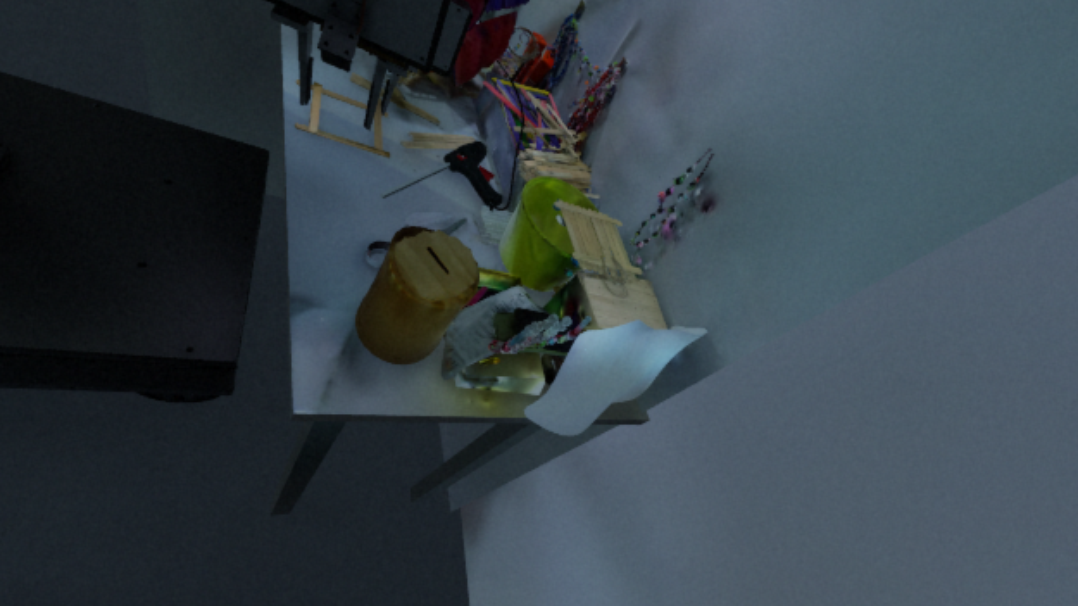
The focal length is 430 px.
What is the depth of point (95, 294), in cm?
63.5
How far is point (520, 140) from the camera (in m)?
0.668
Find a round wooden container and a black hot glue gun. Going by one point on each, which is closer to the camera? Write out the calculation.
Round wooden container: pixel (413, 323), depth ≈ 40.1 cm
Black hot glue gun: pixel (470, 154), depth ≈ 67.6 cm
Comparison: 40.1 < 67.6
Answer: round wooden container
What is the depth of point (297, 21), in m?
0.374
